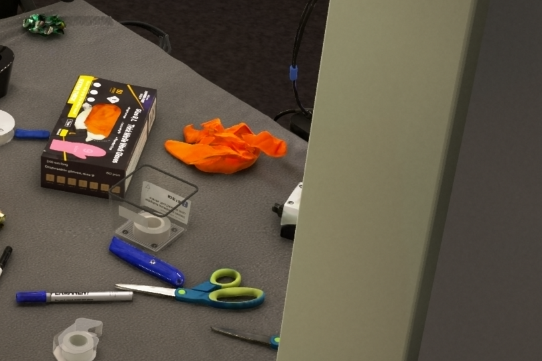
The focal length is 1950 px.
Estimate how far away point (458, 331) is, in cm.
134.4
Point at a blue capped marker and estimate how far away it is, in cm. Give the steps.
Position in the image: (50, 296)
Endpoints: (46, 296), (133, 295)
Span in pixels = √((133 - 46)² + (296 - 295)²) = 87 px
Actual span ≈ 12.1 cm
Distance from the camera = focal length × actual span / span in pixels = 1950 × 12.1 / 87 = 271.2 cm
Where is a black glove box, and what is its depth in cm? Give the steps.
Position in the image: (81, 137)
Endpoints: (53, 129), (145, 147)
Span in pixels = √((145 - 53)² + (147 - 129)²) = 94 px
Actual span ≈ 15.1 cm
Distance from the camera = focal length × actual span / span in pixels = 1950 × 15.1 / 94 = 313.2 cm
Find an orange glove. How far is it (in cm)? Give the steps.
Position in the image: (242, 143)
Endpoints: (223, 173), (227, 128)
Span in pixels = √((227 - 223)² + (173 - 128)²) = 45 px
Actual span ≈ 7.3 cm
Distance from the camera = focal length × actual span / span in pixels = 1950 × 7.3 / 45 = 316.3 cm
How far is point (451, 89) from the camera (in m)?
1.26
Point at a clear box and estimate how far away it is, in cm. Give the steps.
Position in the image: (129, 198)
Endpoints: (108, 189), (188, 225)
Span in pixels = √((188 - 108)² + (225 - 189)²) = 88 px
Actual span ≈ 13.2 cm
Distance from the camera = focal length × actual span / span in pixels = 1950 × 13.2 / 88 = 292.5 cm
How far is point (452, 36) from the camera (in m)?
1.24
